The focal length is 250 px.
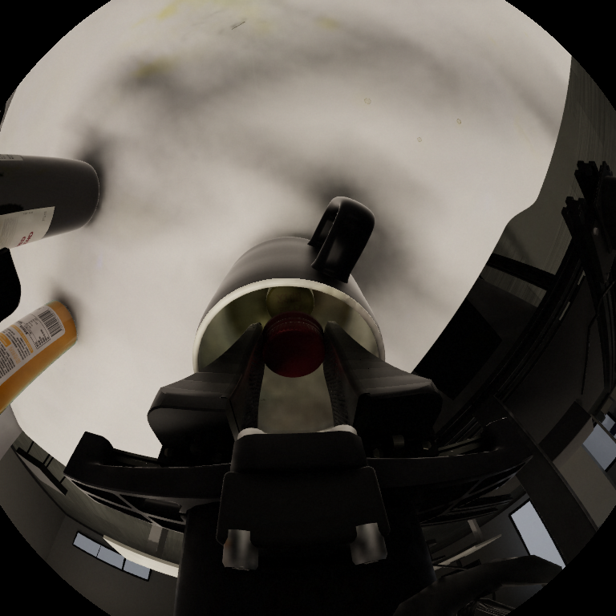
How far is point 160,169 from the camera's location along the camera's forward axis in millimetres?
140

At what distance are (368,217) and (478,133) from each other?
16.6 cm

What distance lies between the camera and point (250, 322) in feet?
0.58

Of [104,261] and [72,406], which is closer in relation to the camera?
[104,261]

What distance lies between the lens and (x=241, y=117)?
132mm

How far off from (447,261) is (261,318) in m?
0.15

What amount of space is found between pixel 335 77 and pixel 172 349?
0.820 ft

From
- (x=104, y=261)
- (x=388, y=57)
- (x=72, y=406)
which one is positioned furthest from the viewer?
(x=72, y=406)

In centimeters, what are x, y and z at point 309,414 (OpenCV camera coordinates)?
(0.1, 5.8, 12.8)

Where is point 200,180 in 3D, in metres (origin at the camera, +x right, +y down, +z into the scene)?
(-0.073, -0.088, 0.147)

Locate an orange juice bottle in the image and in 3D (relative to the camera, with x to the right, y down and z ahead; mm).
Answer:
(56,330), at (-232, 21, 149)

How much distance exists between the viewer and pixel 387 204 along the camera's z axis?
0.16 metres

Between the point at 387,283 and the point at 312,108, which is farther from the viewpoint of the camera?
the point at 387,283

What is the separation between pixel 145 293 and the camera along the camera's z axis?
174mm

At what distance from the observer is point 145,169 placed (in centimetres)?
13.8

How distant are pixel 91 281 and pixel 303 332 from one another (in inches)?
7.97

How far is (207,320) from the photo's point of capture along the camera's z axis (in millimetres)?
87

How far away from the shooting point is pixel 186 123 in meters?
0.13
